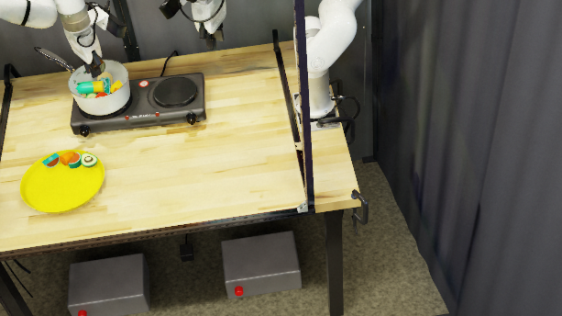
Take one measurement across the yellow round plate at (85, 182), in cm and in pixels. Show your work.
Actual size ≈ 24.3 cm
Edge pixels: (21, 179), (99, 189)
Size in the image = sqrt((99 - 21)^2 + (189 - 179)^2) = 79 px
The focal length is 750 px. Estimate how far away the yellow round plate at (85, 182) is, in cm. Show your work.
Distance from the camera = focal length * actual size / size in the image = 750 * 24.3 / 79 = 230.7 cm
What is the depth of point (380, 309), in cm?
277.5
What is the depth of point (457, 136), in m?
2.23
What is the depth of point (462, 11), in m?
2.00
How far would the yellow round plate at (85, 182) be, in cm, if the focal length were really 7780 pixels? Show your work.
Distance from the camera = focal length * actual size / size in the image = 7780 * 24.3 / 79 = 2393.1 cm
